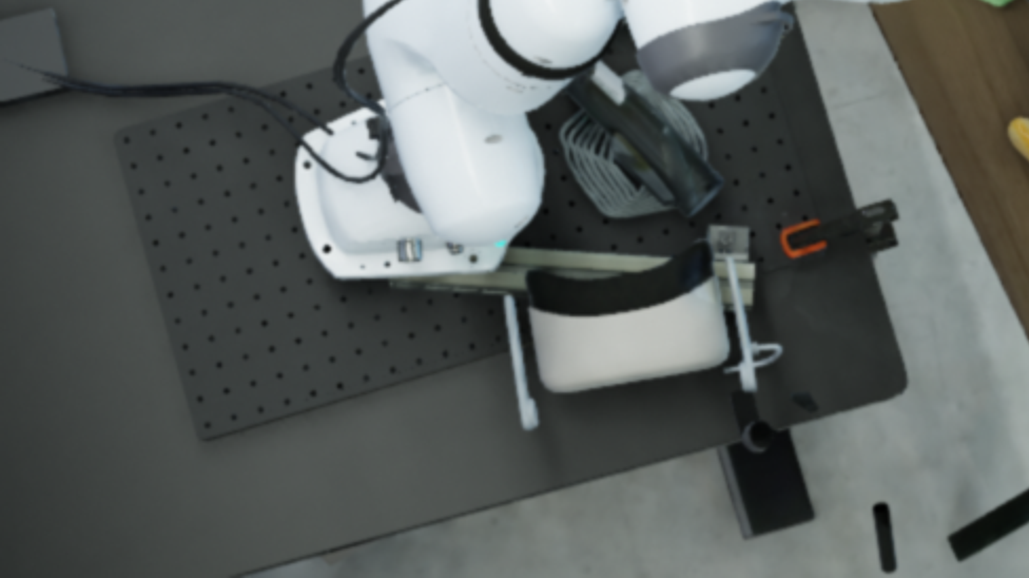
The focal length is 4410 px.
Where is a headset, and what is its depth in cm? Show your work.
Pixel: (680, 317)
Opposite edges: (533, 333), (720, 301)
Span in the image = sqrt((720 - 533)^2 + (333 - 301)^2) = 190 px
Physical span: about 16.9 cm
Depth = focal length * physical span / span in the image = 4410 * 16.9 / 190 = 392.3 cm
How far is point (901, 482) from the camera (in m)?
4.744
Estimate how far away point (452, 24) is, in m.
3.531
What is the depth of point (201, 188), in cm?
406.2
